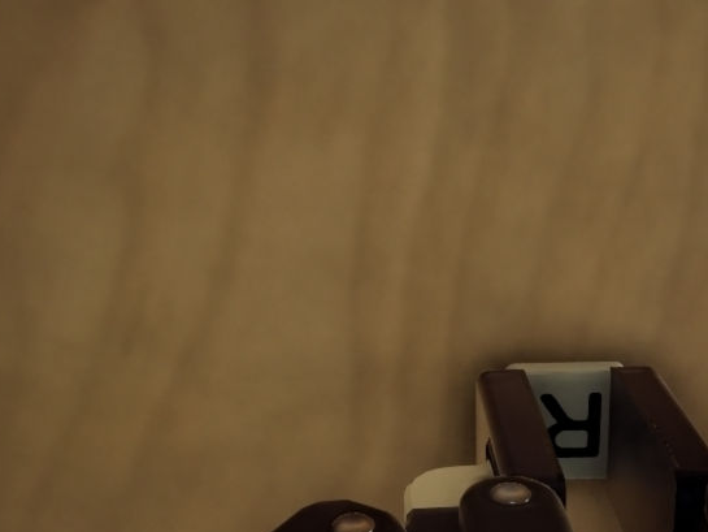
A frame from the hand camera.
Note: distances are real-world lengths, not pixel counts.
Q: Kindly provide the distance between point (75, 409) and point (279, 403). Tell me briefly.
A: 1.3 in
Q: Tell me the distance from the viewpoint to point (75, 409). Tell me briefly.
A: Roughly 6.7 in.
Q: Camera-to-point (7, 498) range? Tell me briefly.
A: That's 6.9 in.
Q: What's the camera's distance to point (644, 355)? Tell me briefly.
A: About 6.6 in from the camera.
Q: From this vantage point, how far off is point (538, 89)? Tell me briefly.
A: 6.1 in.
